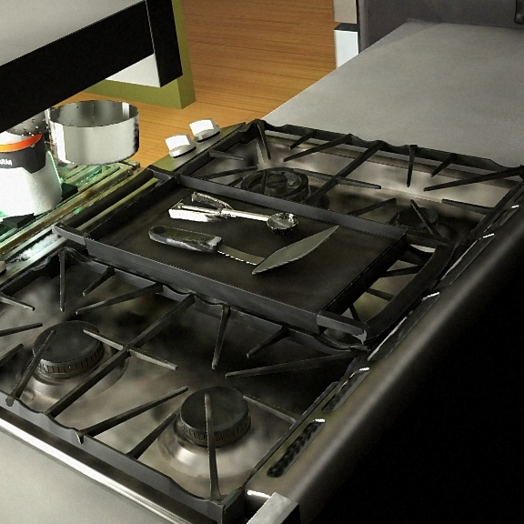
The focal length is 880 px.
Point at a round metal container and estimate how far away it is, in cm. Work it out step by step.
Location: (99, 123)
Edge pixels: (49, 133), (139, 133)
Size in pixels = 139 - 49 = 90 px
Actual size ≈ 7.1 cm
Depth = focal length * actual size / size in pixels = 880 * 7.1 / 90 = 69.4 cm
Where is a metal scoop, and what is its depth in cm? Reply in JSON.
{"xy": [277, 223], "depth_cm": 120.8}
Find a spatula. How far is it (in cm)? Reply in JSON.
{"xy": [182, 236], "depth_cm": 120.2}
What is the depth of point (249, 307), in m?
1.084
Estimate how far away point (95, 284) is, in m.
1.199
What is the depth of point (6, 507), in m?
0.932
